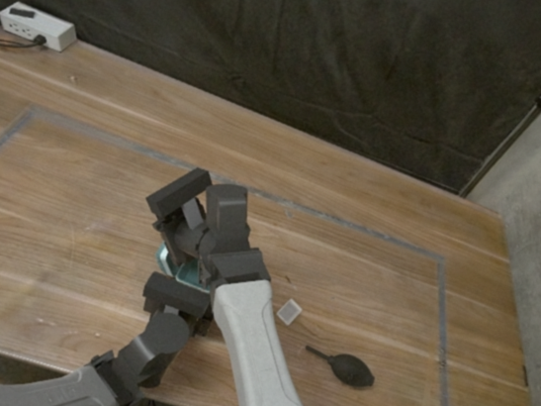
From this vantage point, how far off is the surface at (152,341)?
Answer: 0.487m
From this vantage point, how far off is the white power strip near (47,33)?
Answer: 0.968m
From this vantage point, how far off is the black air blower near (349,370)?
Answer: 0.666m
From this vantage point, how far off is the small translucent case near (290,314)?
Answer: 0.745m
From this vantage point, how far off is the surface at (300,202)?
Answer: 0.920m
From this vantage point, how far off is the surface at (448,129)?
Answer: 0.989m
Q: distance between the small translucent case near (290,314) and the black air blower near (349,370)?
Answer: 0.157m
Which one is more in the foreground, the surface at (245,2) or the surface at (531,149)?
Answer: the surface at (245,2)
